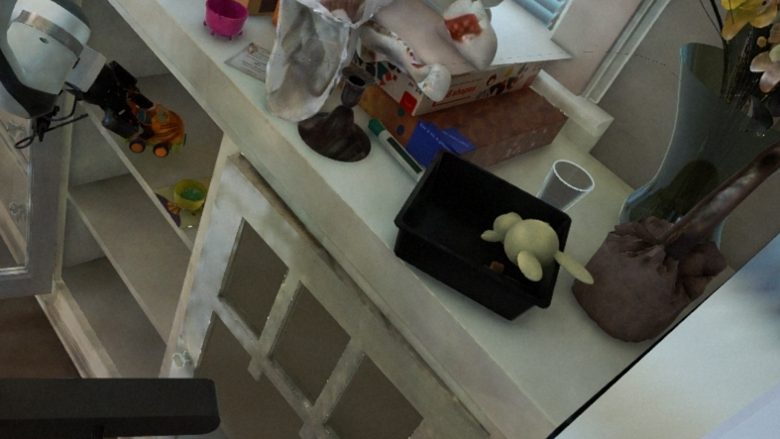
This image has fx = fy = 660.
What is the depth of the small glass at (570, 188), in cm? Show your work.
Actual span ≈ 5.0 cm
Endpoints: (547, 175), (584, 196)
Span in the image = √((584 - 547)² + (196 - 175)²) = 43 px
Depth = focal length × actual span / span in the image = 660 × 5.0 / 43 = 76.7 cm
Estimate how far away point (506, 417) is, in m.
0.65
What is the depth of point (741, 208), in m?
0.87
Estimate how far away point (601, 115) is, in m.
0.95
